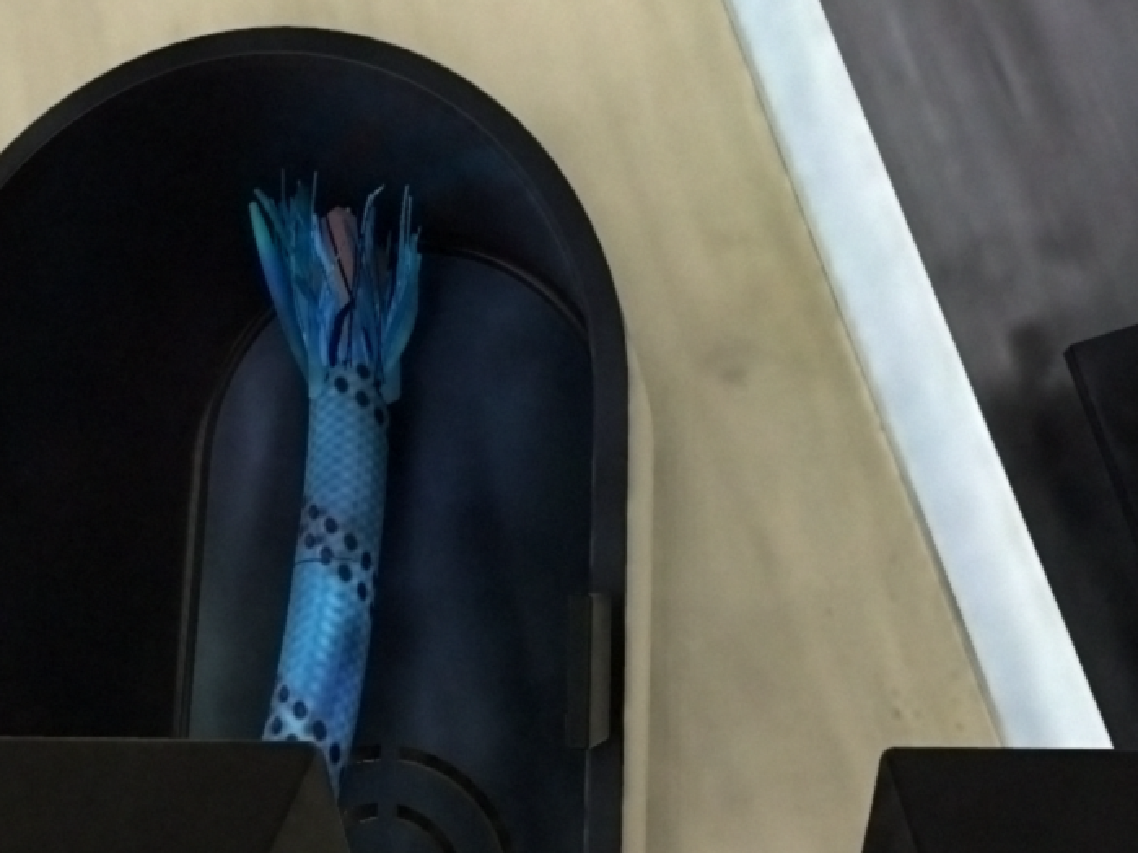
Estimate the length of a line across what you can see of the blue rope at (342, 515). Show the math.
Actual size ≈ 7.9 cm
Edge pixels: (335, 208), (348, 753)
Apparent size = √((348 - 335)² + (753 - 208)²) = 545 px
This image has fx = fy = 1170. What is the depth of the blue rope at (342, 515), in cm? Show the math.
Depth = focal length · actual size / apparent size = 1170 · 7.9 / 545 = 17.0 cm
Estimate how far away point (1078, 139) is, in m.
1.041
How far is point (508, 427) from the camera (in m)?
0.190
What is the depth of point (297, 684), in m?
0.163
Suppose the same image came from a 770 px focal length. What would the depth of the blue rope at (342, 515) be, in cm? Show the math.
Depth = focal length · actual size / apparent size = 770 · 7.9 / 545 = 11.2 cm
